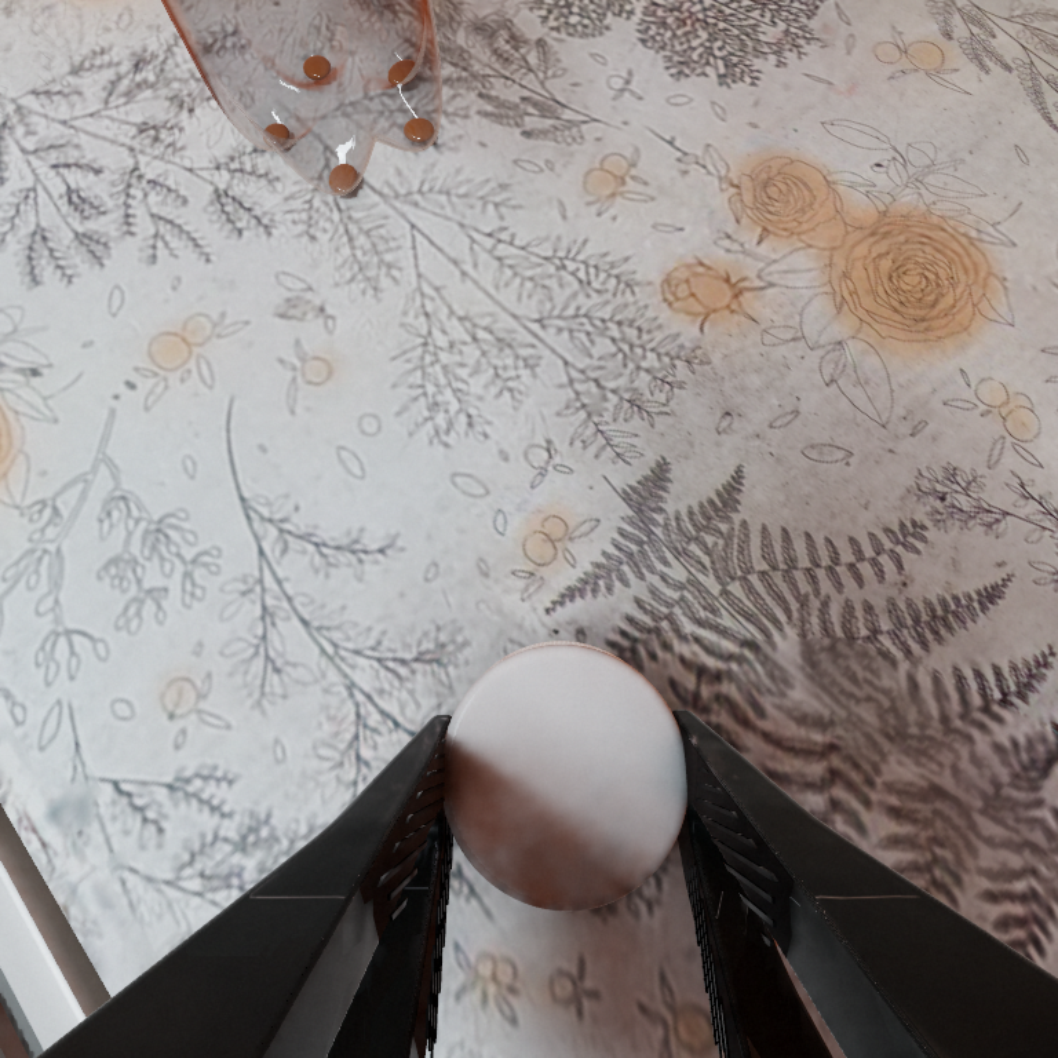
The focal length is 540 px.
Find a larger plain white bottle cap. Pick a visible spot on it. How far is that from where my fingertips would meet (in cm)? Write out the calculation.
Where the fingertips would meet: at (561, 741), depth ≈ 9.4 cm
Larger plain white bottle cap: at (573, 790), depth ≈ 8.1 cm
Forward = object depth − fingertip depth = 8.1 − 9.4 = -1.3 cm
Right of the fingertips ≈ 0.1 cm
Down from the fingertips ≈ 0.2 cm
Total distance = √(forward² + right² + down²) = √((-1.3)² + 0.1² + 0.2²) = 1.3 cm
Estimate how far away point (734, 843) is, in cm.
6.3
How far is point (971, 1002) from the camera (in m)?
0.036
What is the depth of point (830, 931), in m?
0.044
